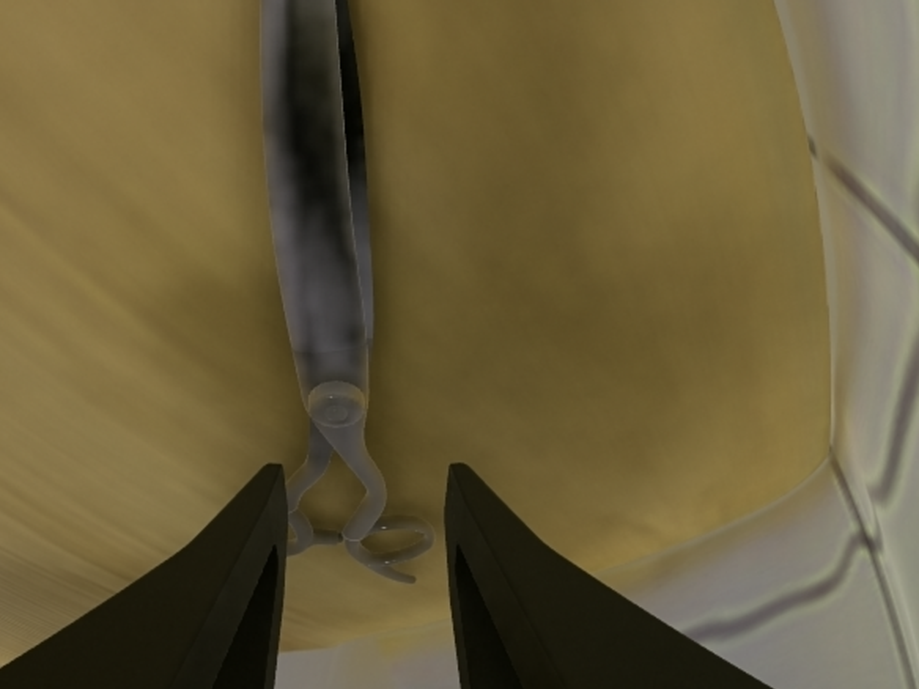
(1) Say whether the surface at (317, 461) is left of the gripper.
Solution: Yes
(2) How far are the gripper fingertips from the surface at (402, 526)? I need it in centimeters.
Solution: 4.3 centimeters
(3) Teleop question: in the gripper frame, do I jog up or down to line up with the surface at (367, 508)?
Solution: Down
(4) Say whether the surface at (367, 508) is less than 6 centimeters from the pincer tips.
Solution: Yes
